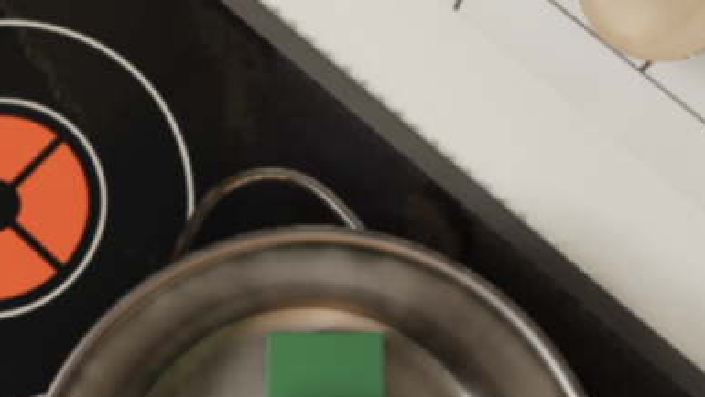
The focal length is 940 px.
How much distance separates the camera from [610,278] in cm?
26.0

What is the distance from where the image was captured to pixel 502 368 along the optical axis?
0.224 meters

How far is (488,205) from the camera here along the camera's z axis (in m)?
0.258

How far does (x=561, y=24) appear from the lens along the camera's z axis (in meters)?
0.244

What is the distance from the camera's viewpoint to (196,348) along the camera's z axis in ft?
0.789

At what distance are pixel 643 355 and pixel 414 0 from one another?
116 millimetres

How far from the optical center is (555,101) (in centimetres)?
27.1

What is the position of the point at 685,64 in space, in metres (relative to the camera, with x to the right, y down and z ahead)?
(0.075, -0.030, 0.222)

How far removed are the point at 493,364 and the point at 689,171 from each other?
7.7 centimetres

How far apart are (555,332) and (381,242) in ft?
0.242

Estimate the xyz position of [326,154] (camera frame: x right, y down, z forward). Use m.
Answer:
(-0.007, -0.012, 0.258)

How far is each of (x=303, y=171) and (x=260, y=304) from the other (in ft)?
0.127

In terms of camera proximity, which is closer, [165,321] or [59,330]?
[165,321]

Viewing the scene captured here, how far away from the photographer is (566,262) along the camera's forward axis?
0.839ft

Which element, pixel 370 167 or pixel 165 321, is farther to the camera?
pixel 370 167

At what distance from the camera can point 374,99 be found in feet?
0.861
